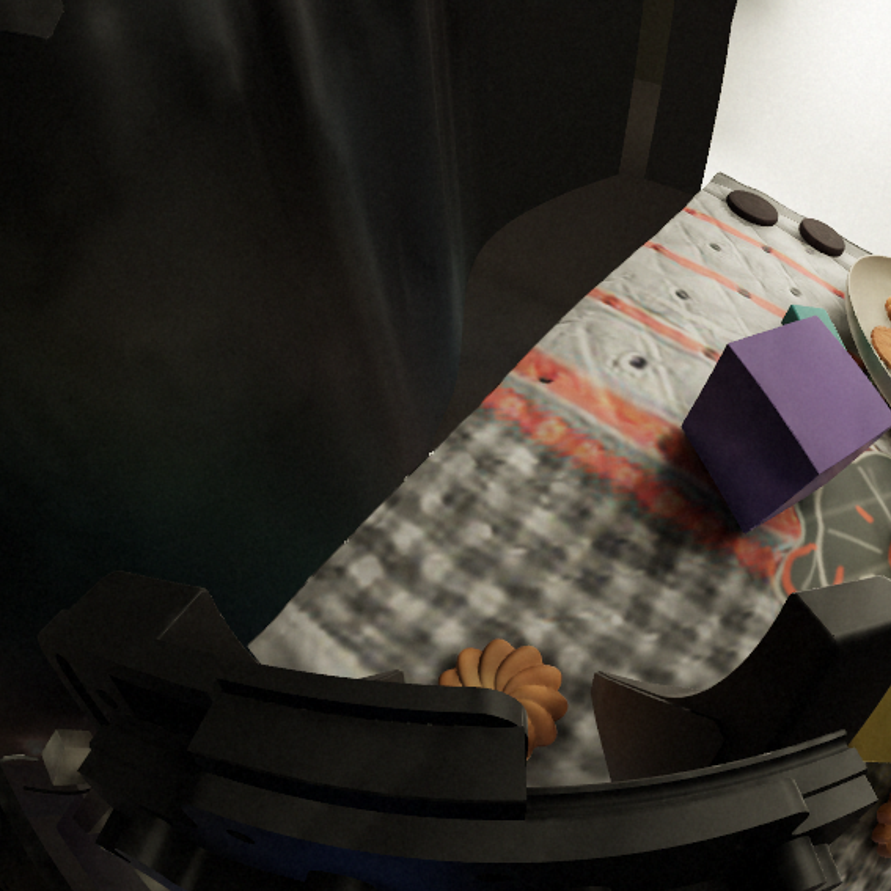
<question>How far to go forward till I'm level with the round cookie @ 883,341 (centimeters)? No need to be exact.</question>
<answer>14cm.</answer>
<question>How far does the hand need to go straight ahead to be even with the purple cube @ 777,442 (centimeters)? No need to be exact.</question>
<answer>3cm.</answer>
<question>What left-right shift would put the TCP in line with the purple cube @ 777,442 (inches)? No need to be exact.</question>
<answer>4in to the right.</answer>
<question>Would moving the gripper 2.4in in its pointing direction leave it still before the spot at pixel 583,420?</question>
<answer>Yep.</answer>
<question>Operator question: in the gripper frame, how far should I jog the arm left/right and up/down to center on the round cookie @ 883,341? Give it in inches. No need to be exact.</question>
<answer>10in to the right, then 4in up.</answer>
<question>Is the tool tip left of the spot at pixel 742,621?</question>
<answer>Yep.</answer>
